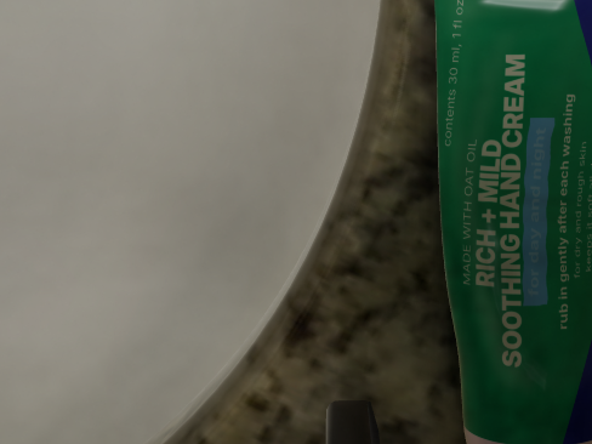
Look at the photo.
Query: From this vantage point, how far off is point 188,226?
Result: 27.4 centimetres.
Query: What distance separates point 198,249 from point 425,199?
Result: 10.0 centimetres.
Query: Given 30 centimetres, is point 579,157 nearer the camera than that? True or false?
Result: True.
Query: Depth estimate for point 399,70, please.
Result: 17.7 centimetres.
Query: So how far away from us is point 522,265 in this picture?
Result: 17.0 centimetres.
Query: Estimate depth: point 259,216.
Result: 25.7 centimetres.
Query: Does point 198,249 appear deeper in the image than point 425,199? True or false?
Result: True.
